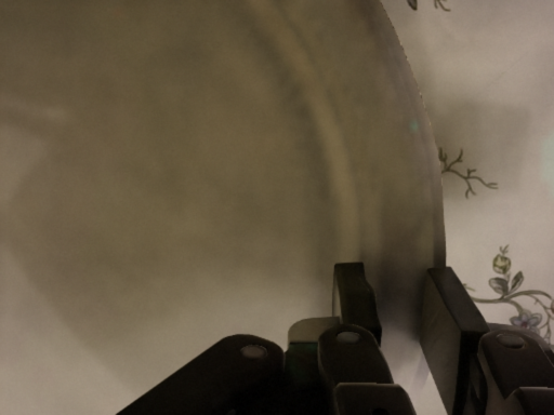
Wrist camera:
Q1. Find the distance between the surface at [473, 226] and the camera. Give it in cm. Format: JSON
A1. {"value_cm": 24.4}

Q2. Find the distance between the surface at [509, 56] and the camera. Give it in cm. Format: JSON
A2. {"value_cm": 22.7}

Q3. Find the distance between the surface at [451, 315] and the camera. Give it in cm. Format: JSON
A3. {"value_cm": 14.1}

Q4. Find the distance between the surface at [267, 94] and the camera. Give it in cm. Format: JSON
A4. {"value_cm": 18.4}

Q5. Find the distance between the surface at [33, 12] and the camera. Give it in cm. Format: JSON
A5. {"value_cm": 20.3}

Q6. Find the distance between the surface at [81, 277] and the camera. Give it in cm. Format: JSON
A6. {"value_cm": 22.2}

